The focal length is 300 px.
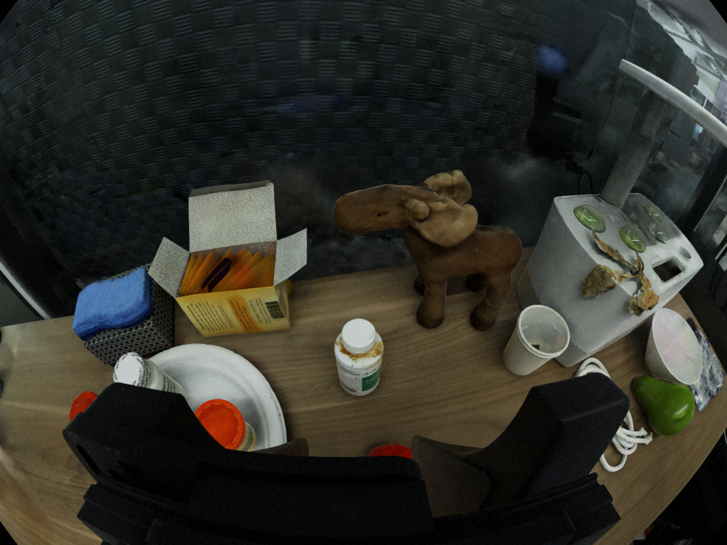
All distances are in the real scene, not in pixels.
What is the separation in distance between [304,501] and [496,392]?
31.7 centimetres

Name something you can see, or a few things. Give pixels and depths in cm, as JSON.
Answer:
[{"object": "white paper cup", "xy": [553, 337], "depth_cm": 28.2}, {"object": "green oval pod", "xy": [634, 237], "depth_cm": 22.9}, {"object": "brown toy moose", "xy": [450, 231], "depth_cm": 23.9}, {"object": "white indoor herb planter", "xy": [588, 336], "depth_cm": 24.7}, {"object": "blue kitchen sponge", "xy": [101, 310], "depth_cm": 25.0}, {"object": "yellow open box", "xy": [235, 221], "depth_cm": 32.2}]

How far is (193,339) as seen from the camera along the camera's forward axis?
1.069 ft

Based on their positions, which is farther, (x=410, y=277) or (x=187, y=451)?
(x=410, y=277)

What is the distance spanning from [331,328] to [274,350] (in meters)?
0.070

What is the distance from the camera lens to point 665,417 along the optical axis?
0.197m

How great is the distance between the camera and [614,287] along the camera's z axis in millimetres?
202

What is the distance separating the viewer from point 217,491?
0.090 ft

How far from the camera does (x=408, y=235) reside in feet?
0.874

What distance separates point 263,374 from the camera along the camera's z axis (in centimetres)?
30.3

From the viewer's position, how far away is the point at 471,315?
1.117 feet

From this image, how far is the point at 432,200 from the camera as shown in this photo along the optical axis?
0.238 m

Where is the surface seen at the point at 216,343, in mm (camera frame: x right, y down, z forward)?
(-174, 84, 325)

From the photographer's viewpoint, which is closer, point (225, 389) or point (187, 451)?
point (187, 451)

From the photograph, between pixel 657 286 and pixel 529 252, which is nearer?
pixel 657 286

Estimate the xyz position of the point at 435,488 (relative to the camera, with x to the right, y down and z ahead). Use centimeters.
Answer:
(2.7, 8.2, 9.3)

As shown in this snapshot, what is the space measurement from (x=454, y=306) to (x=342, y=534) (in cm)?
35.9

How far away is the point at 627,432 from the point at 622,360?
4.67 inches
